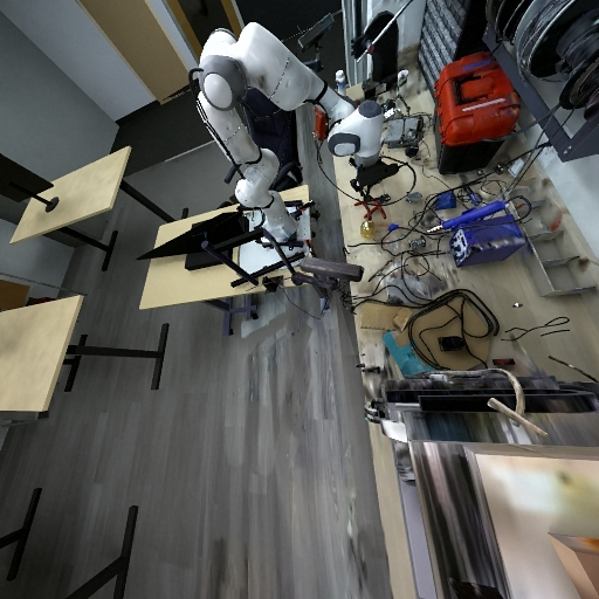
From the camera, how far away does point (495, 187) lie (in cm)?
88.0

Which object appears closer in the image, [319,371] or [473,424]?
[473,424]

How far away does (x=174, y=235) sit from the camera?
59.92 inches

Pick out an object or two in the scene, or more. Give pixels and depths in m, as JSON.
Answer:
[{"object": "blue sheet", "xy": [405, 360], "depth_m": 0.773}, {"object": "blue hot air soldering station", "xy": [489, 240], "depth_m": 0.703}, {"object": "brown cardboard sheet", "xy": [443, 316], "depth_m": 0.782}]

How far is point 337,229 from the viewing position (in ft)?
6.759

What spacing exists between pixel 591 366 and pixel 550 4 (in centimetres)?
99.8

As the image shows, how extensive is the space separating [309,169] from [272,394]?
2485 mm

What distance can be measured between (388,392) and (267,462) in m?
1.564

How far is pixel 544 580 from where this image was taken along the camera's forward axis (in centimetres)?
27.9

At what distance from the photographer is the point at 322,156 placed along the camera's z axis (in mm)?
2428

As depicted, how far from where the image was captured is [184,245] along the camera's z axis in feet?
4.442

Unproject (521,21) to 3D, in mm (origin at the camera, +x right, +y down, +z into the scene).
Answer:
(601, -754, 555)

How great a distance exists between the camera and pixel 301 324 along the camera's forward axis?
187.4 centimetres

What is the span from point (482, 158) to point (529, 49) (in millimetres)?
312

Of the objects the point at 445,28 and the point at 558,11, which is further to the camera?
the point at 445,28

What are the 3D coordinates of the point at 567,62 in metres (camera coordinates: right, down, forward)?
(0.672, -0.593, 0.512)

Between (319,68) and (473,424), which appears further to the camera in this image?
(319,68)

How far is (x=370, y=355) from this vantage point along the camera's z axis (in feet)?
2.724
